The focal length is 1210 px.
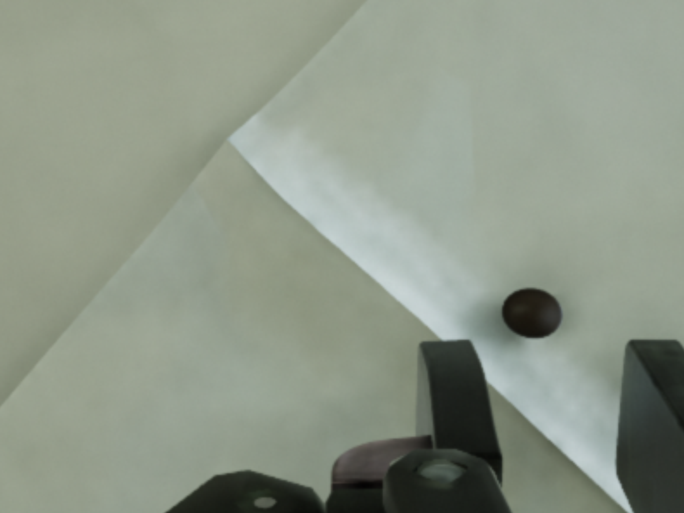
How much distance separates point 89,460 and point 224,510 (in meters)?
0.10

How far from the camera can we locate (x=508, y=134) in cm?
18.9

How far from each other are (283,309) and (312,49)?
4.2 cm

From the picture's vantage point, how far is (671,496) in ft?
0.48

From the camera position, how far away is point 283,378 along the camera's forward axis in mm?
202

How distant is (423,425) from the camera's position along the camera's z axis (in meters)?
0.16

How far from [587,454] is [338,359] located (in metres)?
0.04

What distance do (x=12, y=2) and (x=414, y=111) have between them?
65 millimetres

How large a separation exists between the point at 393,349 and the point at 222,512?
83 mm

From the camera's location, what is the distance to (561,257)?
0.638ft

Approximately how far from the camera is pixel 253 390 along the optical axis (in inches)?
7.98

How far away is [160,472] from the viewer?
8.16 inches

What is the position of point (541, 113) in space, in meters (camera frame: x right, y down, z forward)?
(0.031, -0.022, 0.187)

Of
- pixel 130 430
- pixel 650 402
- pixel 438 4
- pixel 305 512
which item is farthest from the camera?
pixel 130 430

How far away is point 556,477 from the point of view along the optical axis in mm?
200

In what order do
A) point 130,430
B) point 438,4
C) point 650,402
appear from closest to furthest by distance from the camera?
point 650,402
point 438,4
point 130,430

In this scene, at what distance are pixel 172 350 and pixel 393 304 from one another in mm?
39

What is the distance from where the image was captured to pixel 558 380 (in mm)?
199

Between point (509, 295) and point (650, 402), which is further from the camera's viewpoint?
point (509, 295)

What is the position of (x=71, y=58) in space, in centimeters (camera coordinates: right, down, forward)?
(-4.3, -3.1, 19.1)

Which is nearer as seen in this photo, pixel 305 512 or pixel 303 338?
pixel 305 512

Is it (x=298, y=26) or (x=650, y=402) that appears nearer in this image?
(x=650, y=402)

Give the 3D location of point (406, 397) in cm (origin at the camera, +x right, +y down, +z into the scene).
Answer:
(1.1, 2.3, 20.0)
